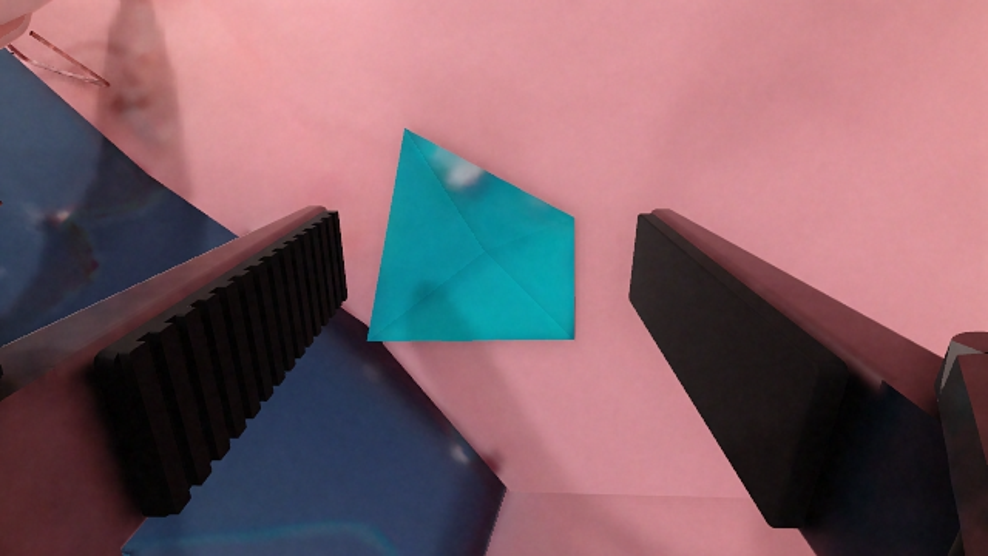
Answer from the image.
### Would you say the teal paper at (510, 283) is wider than 1.7 inches? Write 1 for yes and 0 for no.
1

### What's the camera depth reading for the teal paper at (510, 283) (inches)? Round it.
approx. 5 inches

